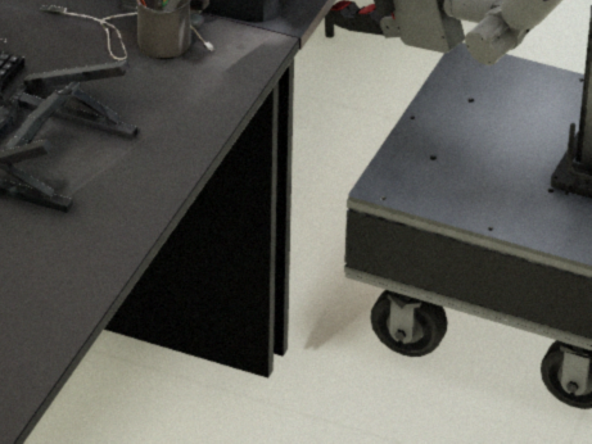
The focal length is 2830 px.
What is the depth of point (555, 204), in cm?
489.9
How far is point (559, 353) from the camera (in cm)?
501.1
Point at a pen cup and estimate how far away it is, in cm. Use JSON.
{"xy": [154, 37], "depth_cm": 464.0}
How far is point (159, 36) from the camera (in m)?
4.636
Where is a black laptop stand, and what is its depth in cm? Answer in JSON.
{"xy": [31, 194], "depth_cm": 436.7}
